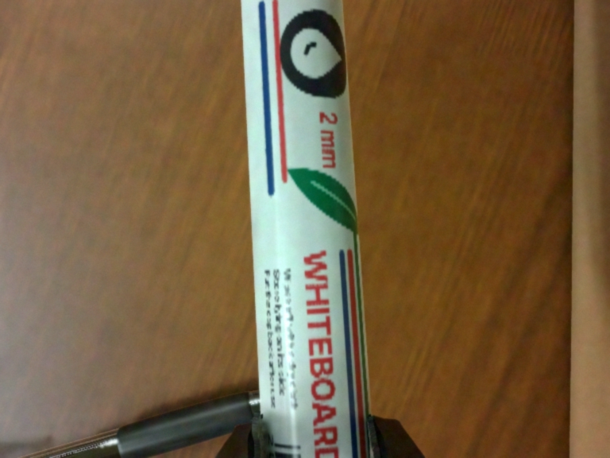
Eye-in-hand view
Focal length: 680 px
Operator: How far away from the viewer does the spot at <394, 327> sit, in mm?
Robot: ~208 mm.
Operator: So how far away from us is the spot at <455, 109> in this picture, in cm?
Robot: ~20.8 cm.
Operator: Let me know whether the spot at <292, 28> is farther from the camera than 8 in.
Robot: No.
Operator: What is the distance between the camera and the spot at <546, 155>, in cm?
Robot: ~20.6 cm.
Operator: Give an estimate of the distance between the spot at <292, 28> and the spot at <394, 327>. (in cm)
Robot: ~13.1 cm.
